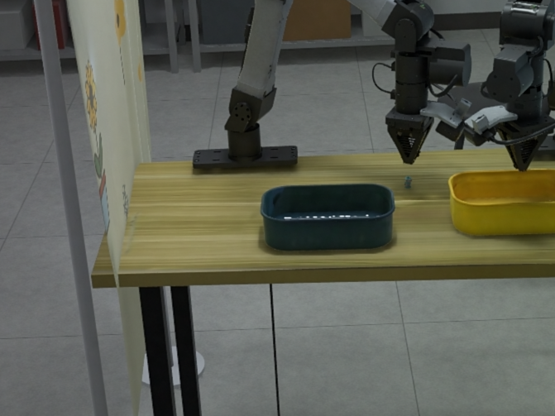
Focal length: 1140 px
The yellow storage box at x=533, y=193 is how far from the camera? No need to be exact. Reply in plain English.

From the look of it, the yellow storage box at x=533, y=193 is 2.0 meters from the camera.

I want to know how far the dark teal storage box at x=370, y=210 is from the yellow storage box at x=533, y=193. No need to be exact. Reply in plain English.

The segment joining the dark teal storage box at x=370, y=210 and the yellow storage box at x=533, y=193 has a length of 0.3 meters.

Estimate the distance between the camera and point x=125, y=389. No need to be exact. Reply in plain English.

The z-distance from the camera to point x=125, y=389 is 2.8 meters.

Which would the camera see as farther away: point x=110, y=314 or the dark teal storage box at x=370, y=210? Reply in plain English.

In terms of distance to the camera, between point x=110, y=314 and the dark teal storage box at x=370, y=210 the larger belongs to point x=110, y=314.

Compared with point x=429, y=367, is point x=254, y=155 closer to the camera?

yes

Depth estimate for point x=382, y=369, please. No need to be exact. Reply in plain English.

The distance from the camera to point x=382, y=369 comes out to 2.9 meters.

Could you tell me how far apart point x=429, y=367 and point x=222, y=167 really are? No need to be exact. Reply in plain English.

The segment joining point x=429, y=367 and point x=222, y=167 has a length of 1.0 meters.

